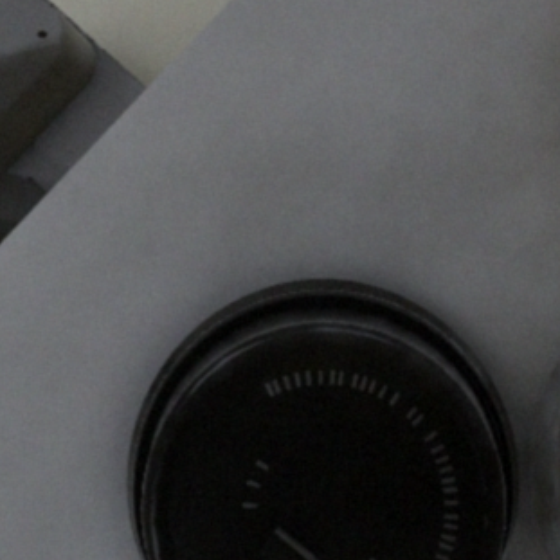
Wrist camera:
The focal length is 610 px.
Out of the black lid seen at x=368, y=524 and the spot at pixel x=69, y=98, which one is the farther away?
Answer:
The spot at pixel x=69, y=98 is farther.
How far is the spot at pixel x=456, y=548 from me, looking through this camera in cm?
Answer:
Somewhere near 11.8 cm.
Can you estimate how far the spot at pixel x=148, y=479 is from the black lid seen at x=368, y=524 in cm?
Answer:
About 4.2 cm, straight-line.
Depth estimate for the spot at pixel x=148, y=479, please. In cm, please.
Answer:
I'd estimate 12.1 cm.
